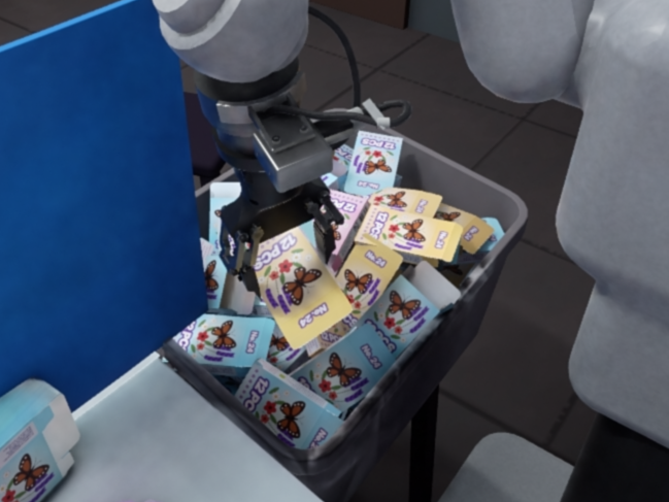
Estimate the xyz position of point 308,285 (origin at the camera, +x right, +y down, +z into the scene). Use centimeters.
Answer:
(-2.4, 3.1, 68.3)

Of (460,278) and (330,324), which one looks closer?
(330,324)

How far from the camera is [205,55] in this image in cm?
45.3

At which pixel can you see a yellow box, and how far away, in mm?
(422,243), 902 mm

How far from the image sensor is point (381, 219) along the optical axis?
0.934 meters

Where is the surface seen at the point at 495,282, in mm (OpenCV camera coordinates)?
(224, 44, 1054)

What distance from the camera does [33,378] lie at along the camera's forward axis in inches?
26.26

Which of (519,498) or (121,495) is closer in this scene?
(121,495)

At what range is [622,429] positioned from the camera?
0.700 metres

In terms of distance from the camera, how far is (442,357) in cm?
99.2

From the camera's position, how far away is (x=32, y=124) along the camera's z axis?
1.805 ft

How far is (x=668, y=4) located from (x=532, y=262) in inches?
64.09

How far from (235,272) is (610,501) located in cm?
43.7

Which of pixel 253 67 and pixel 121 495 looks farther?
pixel 121 495

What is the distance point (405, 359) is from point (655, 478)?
0.837ft

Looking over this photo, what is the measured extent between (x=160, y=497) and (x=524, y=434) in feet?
3.667

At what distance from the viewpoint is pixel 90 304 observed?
0.687 meters

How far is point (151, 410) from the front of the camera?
0.743 meters
